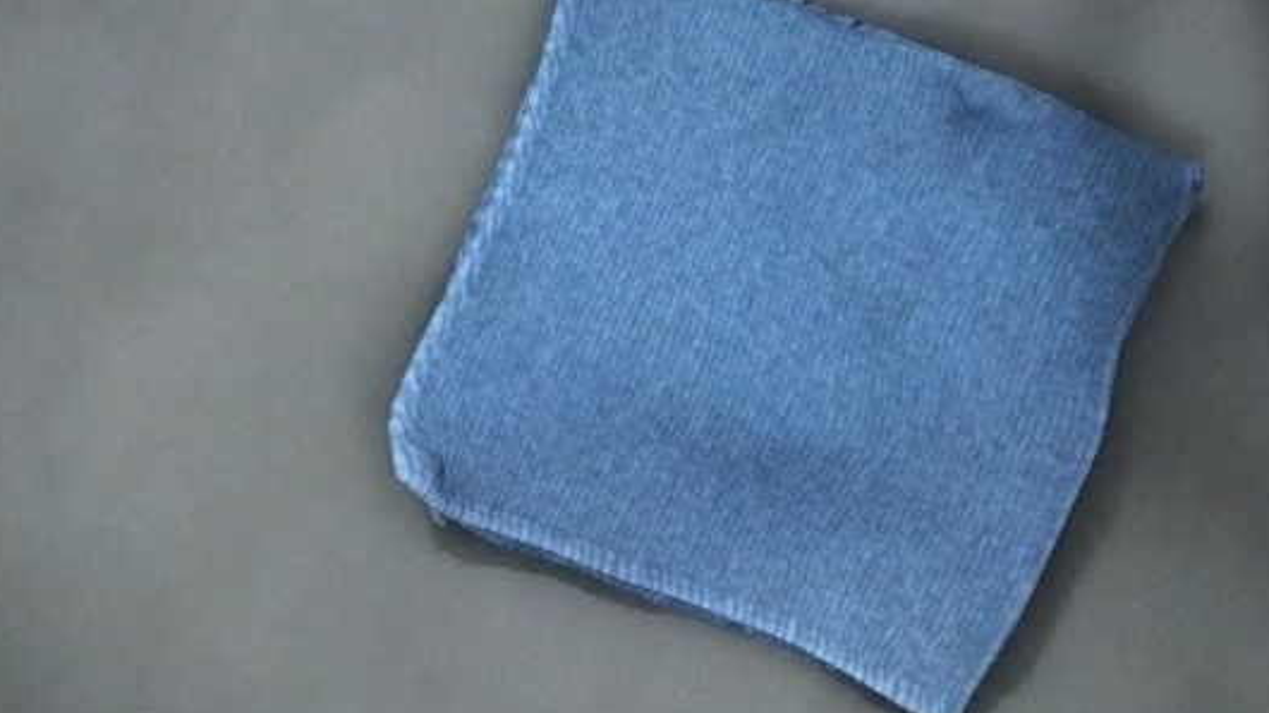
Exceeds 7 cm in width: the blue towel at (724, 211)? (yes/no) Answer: Yes
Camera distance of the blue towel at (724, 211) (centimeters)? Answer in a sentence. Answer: Seen from the camera, the blue towel at (724, 211) lies at a depth of 40.4 cm.
